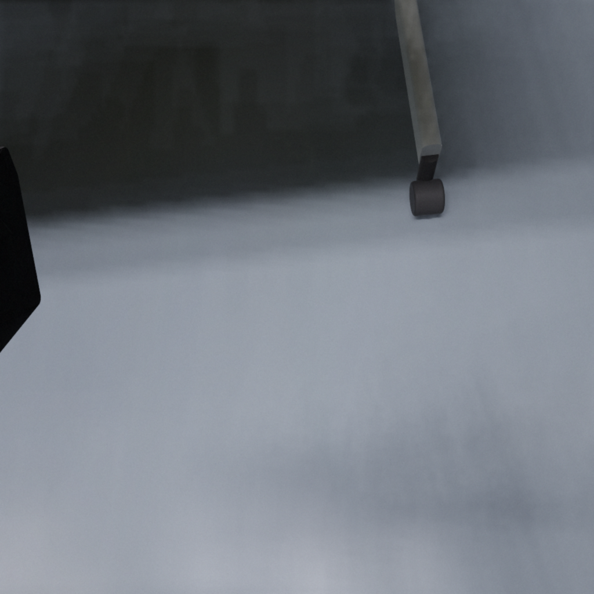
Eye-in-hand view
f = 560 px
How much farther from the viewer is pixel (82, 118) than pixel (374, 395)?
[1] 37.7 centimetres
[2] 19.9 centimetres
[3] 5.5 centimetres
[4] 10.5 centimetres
[2]
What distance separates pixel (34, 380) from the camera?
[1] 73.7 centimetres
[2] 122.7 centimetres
[1]
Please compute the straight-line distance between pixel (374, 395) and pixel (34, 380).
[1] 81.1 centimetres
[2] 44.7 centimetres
[2]
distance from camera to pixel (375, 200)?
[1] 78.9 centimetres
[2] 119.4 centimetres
[1]
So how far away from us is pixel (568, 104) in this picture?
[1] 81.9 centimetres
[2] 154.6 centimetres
[1]
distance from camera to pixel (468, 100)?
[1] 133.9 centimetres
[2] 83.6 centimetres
[2]
